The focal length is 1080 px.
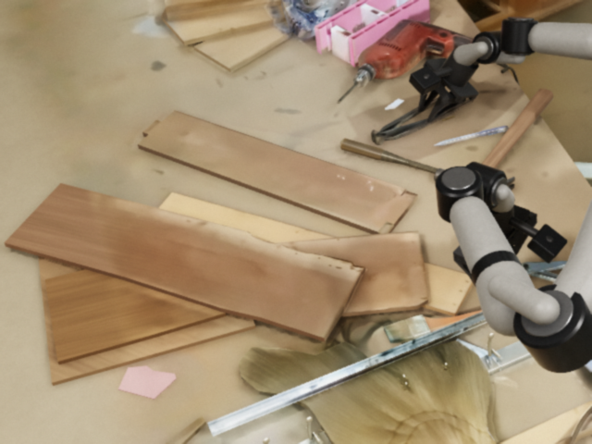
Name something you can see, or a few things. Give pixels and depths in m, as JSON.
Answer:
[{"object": "light brown board", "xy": [57, 371], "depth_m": 1.705}]

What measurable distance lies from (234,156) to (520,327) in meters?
0.917

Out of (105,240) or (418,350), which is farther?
(105,240)

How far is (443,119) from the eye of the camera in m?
2.088

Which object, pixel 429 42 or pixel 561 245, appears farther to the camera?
pixel 429 42

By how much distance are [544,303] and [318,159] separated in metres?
0.860

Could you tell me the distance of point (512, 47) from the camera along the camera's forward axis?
1.878m

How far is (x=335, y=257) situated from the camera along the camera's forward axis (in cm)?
181.9

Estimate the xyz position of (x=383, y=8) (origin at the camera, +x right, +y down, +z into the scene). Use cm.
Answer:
(19.0, -46.4, 234.3)

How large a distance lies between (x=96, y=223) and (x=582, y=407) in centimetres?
90.0

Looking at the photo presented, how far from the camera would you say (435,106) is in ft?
6.628

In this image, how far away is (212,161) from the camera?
2.050 metres

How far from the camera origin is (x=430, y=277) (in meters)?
1.774

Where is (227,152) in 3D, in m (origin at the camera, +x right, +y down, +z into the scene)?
(-0.132, -0.134, 2.066)

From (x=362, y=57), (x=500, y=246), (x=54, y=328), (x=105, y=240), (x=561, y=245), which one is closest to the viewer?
(x=500, y=246)

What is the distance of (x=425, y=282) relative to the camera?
1.756 m

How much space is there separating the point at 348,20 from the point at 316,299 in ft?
2.584

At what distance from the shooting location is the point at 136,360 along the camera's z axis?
1.710 m
